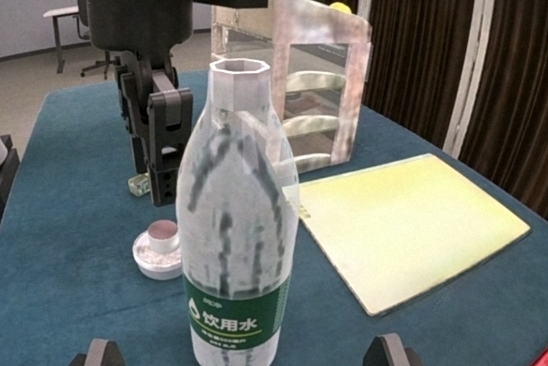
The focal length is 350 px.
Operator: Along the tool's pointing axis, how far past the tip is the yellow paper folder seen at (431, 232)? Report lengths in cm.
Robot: About 20.7 centimetres.
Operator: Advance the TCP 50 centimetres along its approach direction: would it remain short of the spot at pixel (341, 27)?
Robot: No.
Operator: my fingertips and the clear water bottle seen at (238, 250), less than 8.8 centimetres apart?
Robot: Yes.
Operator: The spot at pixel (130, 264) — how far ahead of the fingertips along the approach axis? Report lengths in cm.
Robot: About 17.8 centimetres.
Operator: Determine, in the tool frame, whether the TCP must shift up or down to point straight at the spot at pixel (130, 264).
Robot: Down.
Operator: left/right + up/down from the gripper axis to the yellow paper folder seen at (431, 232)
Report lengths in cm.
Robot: 23.1 centimetres right, then 14.5 centimetres down.
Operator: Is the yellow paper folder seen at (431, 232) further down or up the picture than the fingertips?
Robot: Up.
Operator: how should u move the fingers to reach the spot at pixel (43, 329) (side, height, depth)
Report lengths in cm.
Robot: 16.9 centimetres left, then 15.1 centimetres down, then 8.6 centimetres forward.
